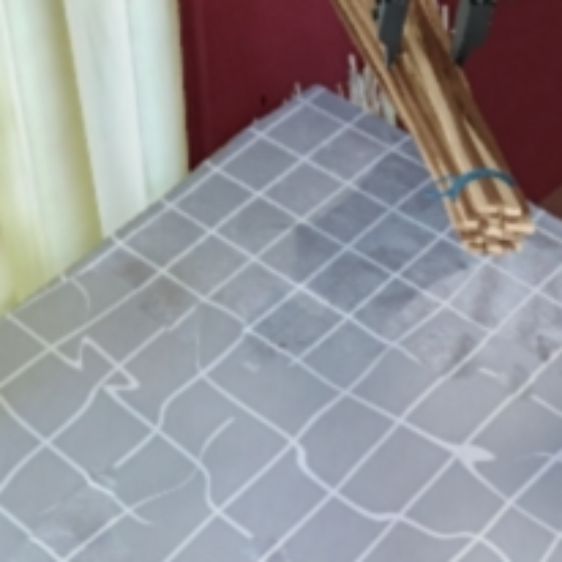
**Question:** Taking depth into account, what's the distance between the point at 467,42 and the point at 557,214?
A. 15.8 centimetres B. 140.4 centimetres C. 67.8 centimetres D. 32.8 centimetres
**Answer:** B. 140.4 centimetres

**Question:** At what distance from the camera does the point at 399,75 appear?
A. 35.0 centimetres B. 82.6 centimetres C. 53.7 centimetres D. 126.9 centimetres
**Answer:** B. 82.6 centimetres

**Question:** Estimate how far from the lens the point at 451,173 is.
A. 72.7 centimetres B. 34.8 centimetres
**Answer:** A. 72.7 centimetres

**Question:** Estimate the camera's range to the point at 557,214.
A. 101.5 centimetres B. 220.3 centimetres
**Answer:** B. 220.3 centimetres

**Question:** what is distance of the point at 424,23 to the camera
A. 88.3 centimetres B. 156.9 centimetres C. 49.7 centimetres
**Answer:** A. 88.3 centimetres

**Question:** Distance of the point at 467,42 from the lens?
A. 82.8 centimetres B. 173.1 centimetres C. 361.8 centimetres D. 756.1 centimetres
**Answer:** A. 82.8 centimetres

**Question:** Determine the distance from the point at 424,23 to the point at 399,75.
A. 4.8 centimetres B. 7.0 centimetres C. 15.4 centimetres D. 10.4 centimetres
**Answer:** B. 7.0 centimetres

